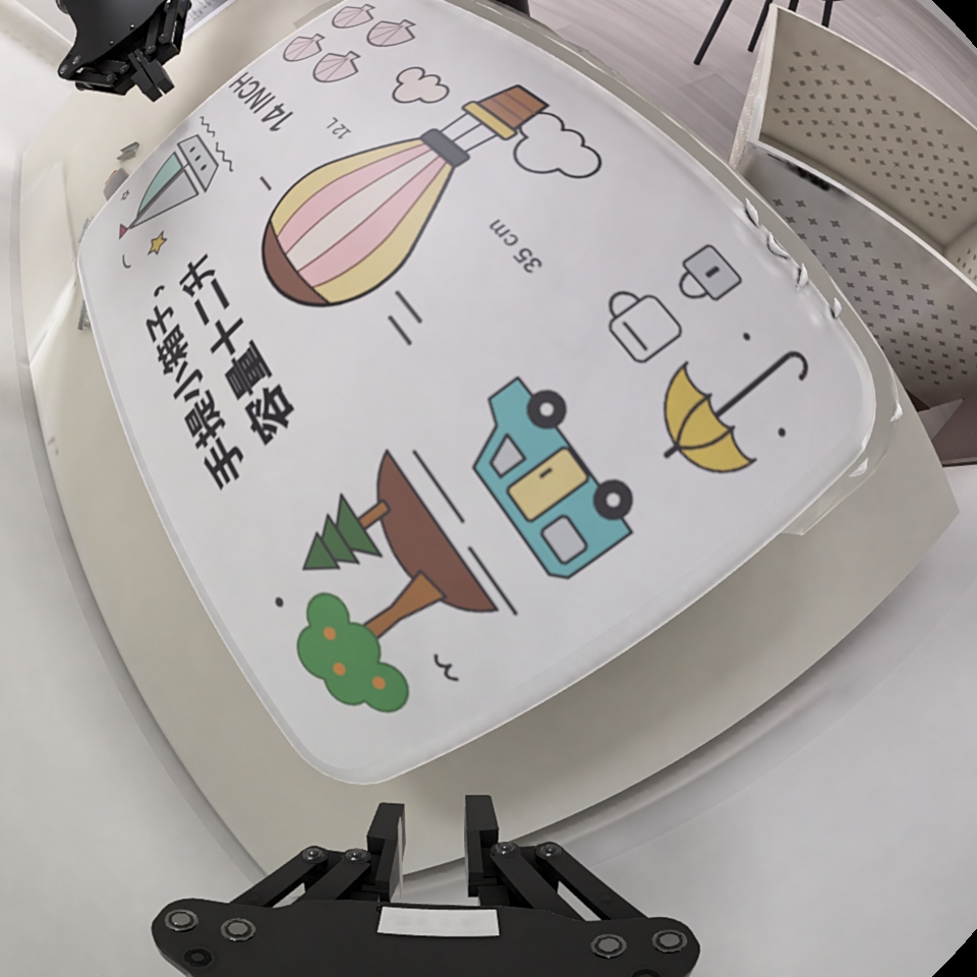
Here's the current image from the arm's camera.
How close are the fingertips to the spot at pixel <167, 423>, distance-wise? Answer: about 0.176 m
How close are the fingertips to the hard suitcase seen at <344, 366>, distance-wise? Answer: about 0.144 m
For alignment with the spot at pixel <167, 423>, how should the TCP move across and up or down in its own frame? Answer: left by 0.113 m, then up by 0.128 m
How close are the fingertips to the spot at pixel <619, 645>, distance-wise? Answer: about 0.076 m
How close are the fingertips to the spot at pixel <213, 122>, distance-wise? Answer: about 0.321 m
